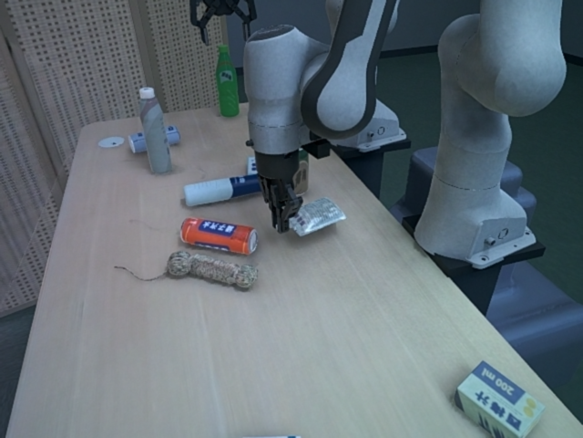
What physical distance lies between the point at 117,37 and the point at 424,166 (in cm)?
117.6

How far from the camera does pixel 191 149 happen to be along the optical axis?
4.057 feet

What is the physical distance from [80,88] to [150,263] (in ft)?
3.223

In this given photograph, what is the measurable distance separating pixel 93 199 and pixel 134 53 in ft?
2.715

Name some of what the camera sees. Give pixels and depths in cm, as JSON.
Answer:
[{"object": "silvery drink pouch", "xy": [319, 210], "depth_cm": 82.9}, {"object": "green bottle", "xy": [223, 81], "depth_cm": 136.0}, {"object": "orange red drink can", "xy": [230, 237], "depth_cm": 80.8}, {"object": "grey-green bottle", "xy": [158, 151], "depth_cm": 107.7}]

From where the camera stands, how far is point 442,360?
0.620m

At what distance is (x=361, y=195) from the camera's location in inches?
39.40

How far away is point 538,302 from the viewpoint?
3.901ft

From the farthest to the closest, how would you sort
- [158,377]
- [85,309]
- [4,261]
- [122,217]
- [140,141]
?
[4,261], [140,141], [122,217], [85,309], [158,377]

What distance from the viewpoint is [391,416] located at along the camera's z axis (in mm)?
553

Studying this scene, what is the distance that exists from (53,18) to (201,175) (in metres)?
0.779

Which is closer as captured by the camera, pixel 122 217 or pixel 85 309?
pixel 85 309

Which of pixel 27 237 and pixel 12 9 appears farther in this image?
pixel 27 237

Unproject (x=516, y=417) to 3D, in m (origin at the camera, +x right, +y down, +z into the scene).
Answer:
(0.267, 0.235, 0.511)

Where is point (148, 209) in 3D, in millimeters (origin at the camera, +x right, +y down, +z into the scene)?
(-324, -22, 977)

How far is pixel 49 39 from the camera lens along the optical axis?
1.370 metres

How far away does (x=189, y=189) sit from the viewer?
0.956 m

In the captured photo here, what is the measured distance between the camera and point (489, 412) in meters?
0.517
